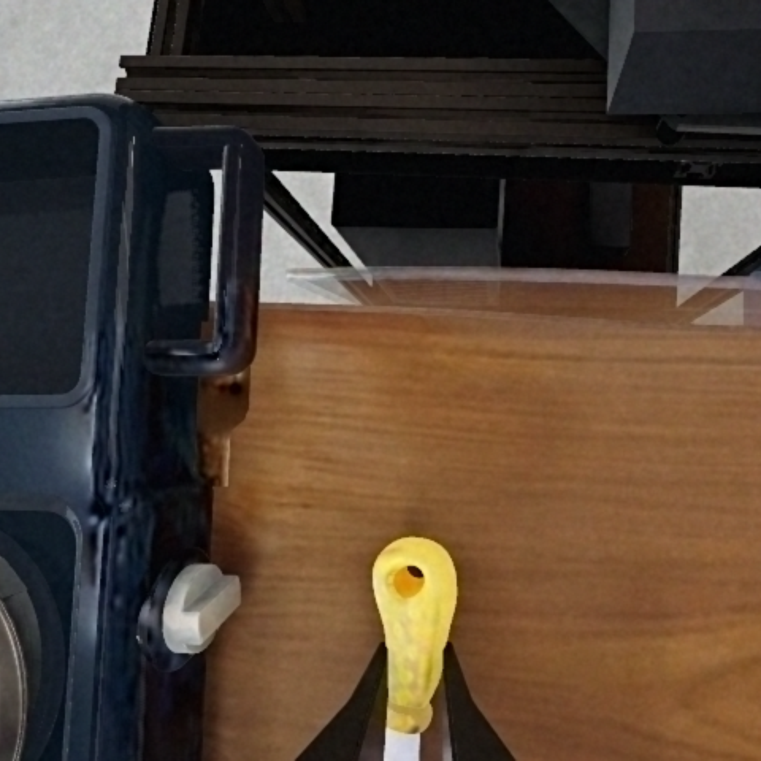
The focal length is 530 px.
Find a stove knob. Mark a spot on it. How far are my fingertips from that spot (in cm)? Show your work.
Where the fingertips would meet: at (418, 660), depth: about 16.4 cm
Stove knob: at (202, 614), depth: about 16.2 cm
Forward = object depth - fingertip depth = 16.2 - 16.4 = -0.2 cm
Right of the fingertips: about -6.7 cm
Down from the fingertips: about -1.5 cm
Total distance = sqrt(forward^2 + right^2 + down^2) = sqrt((-0.2)^2 + (-6.7)^2 + (-1.5)^2) = 6.9 cm
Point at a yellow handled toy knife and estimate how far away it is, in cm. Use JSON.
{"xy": [428, 623], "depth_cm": 15.4}
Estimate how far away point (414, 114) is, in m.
0.264
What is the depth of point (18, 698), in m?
0.140
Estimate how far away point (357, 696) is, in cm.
13.6
